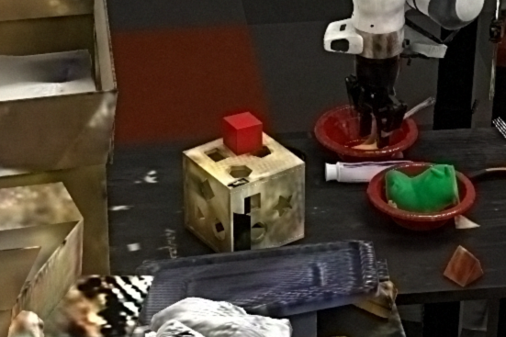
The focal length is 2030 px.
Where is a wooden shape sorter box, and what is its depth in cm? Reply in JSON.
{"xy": [264, 172], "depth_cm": 319.3}
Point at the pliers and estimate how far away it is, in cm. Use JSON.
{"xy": [500, 172], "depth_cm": 343.6}
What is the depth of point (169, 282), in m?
2.980
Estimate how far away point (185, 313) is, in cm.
275.8
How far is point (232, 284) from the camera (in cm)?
294.6
